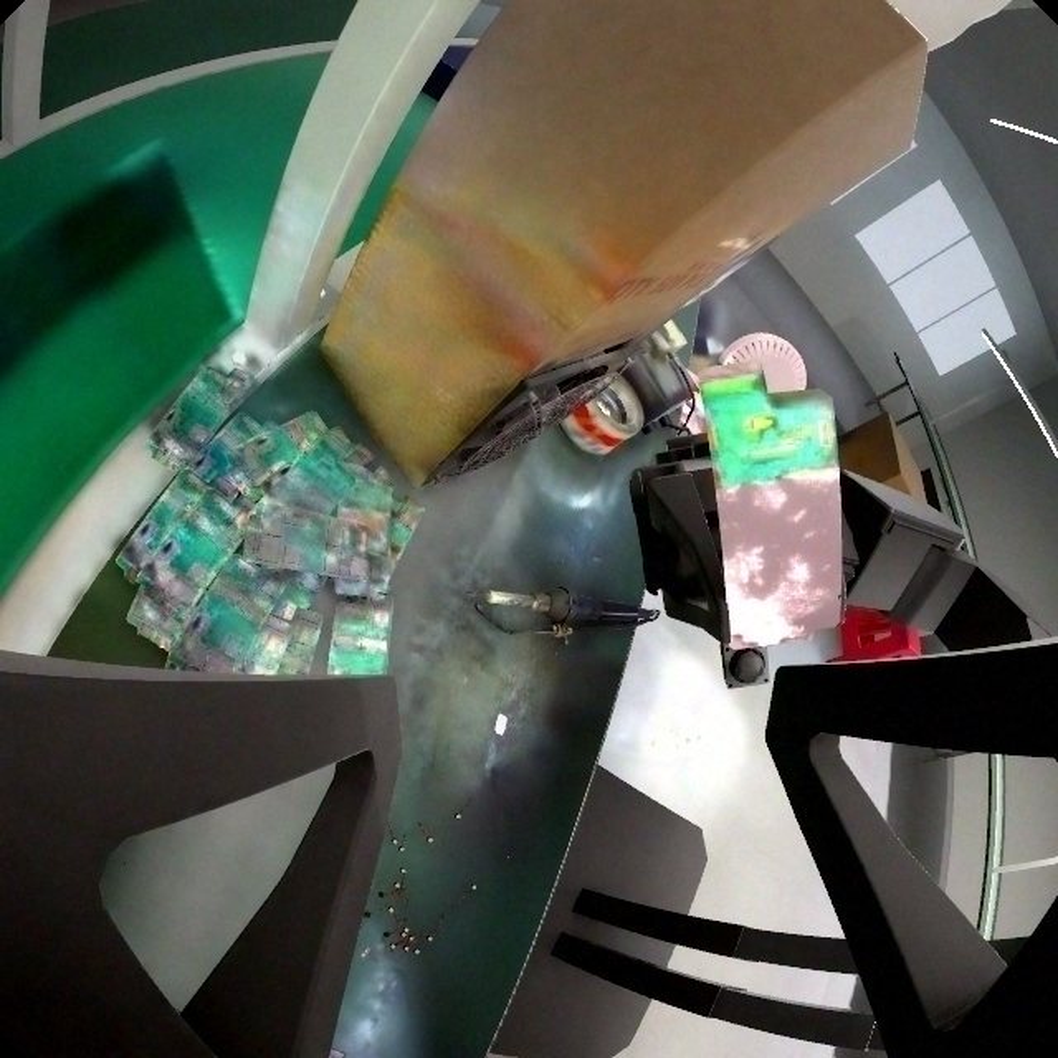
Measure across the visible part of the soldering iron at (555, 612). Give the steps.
Physical size ≈ 3.8 cm
Endpoints: (552, 634), (561, 586)
Size in the image = √((561 − 552)² + (634 − 586)²) = 49 px
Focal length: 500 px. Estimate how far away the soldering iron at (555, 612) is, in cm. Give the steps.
Depth = focal length × physical size ÷ size in the image = 500 × 3.8 ÷ 49 = 38.8 cm
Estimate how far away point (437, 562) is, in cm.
36.4
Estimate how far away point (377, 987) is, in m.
0.219
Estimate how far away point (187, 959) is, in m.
0.166
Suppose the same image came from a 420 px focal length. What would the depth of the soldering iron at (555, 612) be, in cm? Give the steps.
Depth = focal length × physical size ÷ size in the image = 420 × 3.8 ÷ 49 = 32.6 cm
